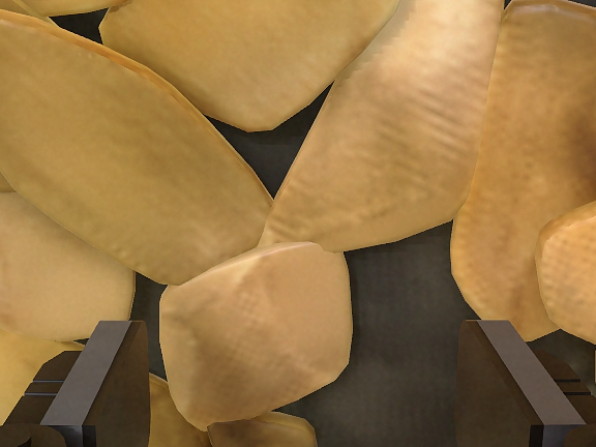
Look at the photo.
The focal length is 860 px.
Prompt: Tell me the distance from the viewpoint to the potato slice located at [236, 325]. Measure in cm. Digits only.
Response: 16.6

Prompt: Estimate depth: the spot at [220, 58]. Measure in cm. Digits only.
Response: 14.5

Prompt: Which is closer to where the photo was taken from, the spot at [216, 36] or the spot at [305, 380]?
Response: spot at [216, 36]

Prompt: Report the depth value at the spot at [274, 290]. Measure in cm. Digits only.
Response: 16.3

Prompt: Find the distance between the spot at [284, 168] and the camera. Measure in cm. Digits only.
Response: 16.4

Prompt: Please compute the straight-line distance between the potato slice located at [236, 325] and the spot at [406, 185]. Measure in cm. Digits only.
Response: 4.3

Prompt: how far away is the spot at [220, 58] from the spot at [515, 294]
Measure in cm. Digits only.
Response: 6.8

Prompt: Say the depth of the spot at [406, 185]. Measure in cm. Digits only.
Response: 15.2

